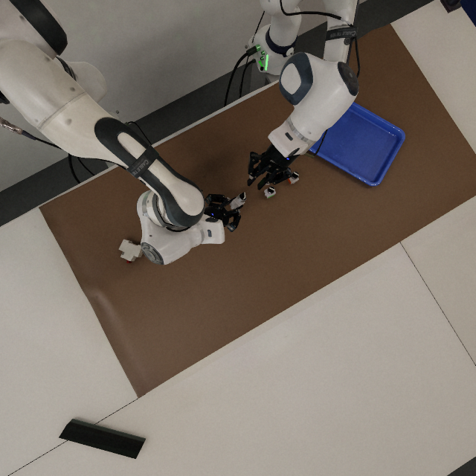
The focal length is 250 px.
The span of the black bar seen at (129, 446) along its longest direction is 274 mm.
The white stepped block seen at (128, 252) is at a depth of 923 mm.
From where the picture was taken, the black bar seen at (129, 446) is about 876 mm away.
